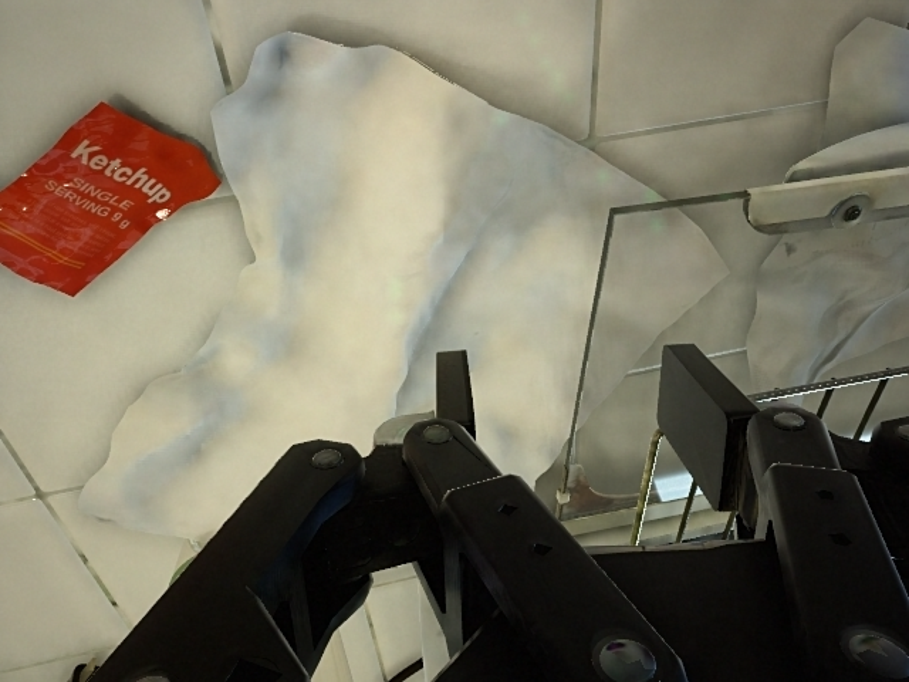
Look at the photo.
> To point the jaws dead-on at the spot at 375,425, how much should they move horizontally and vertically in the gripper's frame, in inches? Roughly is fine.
2 left / 2 down
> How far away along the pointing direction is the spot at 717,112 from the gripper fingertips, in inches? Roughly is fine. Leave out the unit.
4
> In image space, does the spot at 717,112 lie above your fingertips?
yes
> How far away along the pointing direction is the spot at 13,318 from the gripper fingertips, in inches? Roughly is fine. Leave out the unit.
3
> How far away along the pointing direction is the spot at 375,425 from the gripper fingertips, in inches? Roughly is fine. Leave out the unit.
3
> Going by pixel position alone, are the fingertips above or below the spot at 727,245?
below
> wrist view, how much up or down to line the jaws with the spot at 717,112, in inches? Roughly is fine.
2 up
